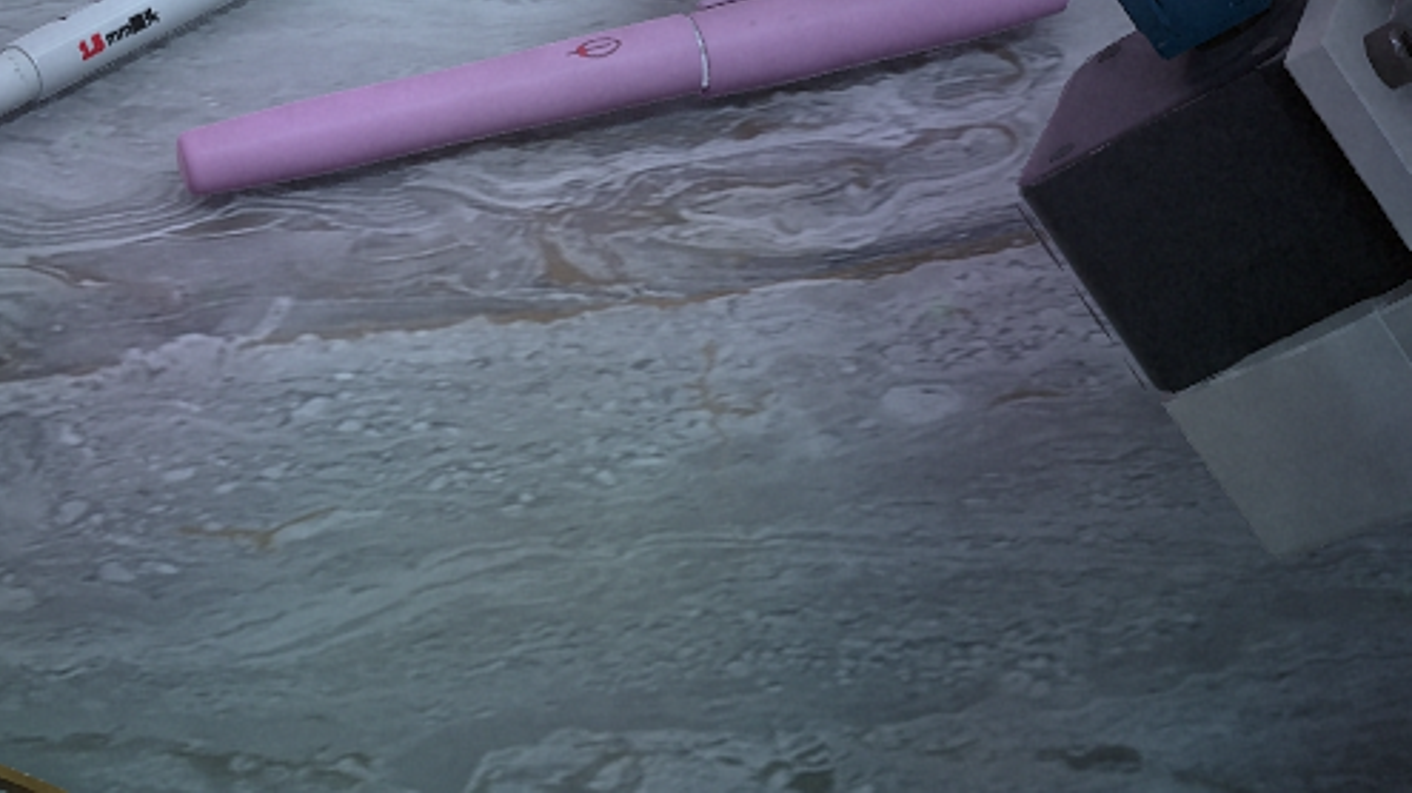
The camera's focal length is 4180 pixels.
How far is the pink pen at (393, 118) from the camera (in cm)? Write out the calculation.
Actual size: about 8.1 cm
Edges: (176, 167), (704, 49)
Size in the image = sqrt((704 - 176)^2 + (167 - 49)^2) = 541 px
Distance from the camera = focal length * actual size / size in the image = 4180 * 8.1 / 541 = 62.6 cm
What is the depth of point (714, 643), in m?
0.509
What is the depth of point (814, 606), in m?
0.514
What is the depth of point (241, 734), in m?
0.498
